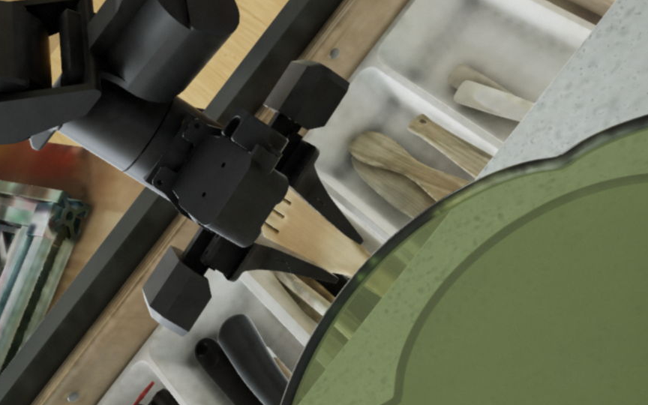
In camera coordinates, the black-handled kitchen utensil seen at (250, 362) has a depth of 764 mm.
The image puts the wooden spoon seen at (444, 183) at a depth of 737 mm.
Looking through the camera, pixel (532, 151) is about 551 mm away.
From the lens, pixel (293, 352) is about 790 mm away.
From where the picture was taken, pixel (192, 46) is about 579 mm away.
